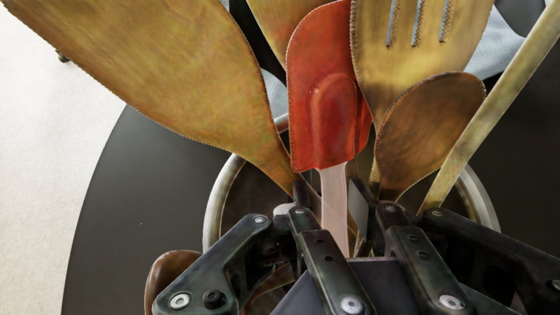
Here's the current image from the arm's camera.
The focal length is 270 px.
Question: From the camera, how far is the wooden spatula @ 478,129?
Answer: ~84 mm

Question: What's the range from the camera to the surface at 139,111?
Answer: ~124 mm

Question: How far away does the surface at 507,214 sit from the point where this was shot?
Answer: ~268 mm

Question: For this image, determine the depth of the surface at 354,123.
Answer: ~141 mm

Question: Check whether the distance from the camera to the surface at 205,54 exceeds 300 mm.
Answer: no

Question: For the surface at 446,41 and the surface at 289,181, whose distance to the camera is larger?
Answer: the surface at 289,181

